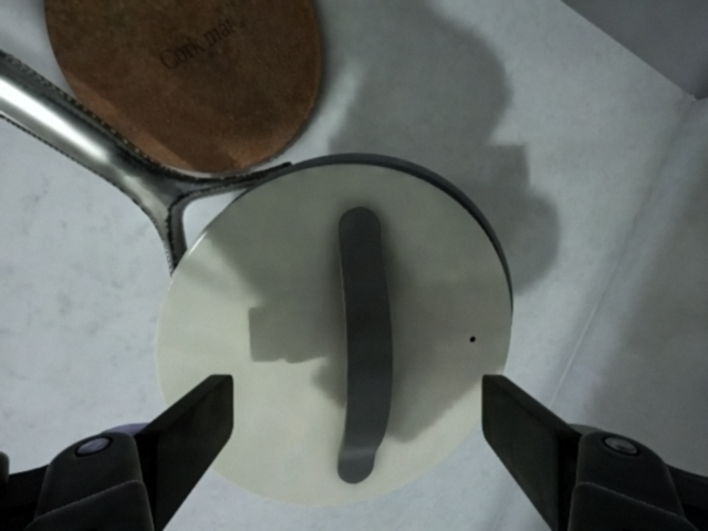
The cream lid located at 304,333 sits 15.3 centimetres from the camera.
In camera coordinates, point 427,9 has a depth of 24.5 centimetres.
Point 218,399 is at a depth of 8.9 centimetres.
